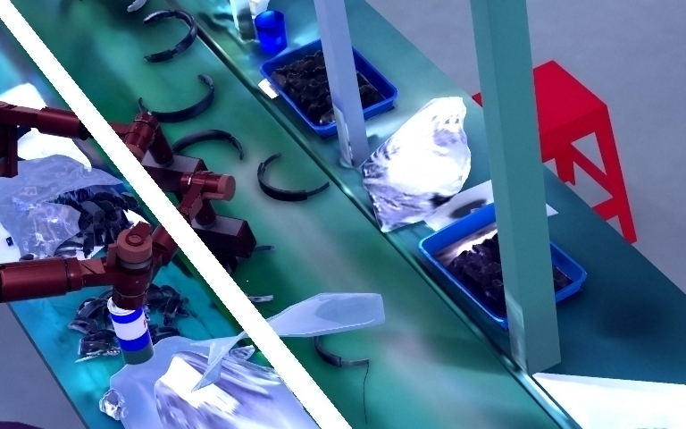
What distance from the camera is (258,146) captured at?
469.6 centimetres

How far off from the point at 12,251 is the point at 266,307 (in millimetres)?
641

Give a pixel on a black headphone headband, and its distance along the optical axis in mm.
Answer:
(184, 43), 5015 mm

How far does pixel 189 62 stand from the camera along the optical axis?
4.999m

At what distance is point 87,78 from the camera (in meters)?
5.007

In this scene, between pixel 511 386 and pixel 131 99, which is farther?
pixel 131 99

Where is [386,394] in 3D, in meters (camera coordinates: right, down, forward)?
(0.086, 0.359, 4.012)

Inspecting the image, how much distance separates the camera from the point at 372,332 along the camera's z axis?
13.631 feet

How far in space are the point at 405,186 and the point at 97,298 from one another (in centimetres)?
71.1

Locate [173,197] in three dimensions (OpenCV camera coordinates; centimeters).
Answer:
(-38.6, -4.0, 459.4)

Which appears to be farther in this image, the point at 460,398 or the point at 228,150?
the point at 228,150

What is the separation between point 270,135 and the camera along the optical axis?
15.490 feet

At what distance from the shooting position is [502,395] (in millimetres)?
3965

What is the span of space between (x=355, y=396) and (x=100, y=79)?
135.2cm

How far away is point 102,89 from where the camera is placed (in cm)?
496.0

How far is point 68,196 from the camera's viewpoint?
458.4 centimetres

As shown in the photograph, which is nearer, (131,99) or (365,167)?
(365,167)

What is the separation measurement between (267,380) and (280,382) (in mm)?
27
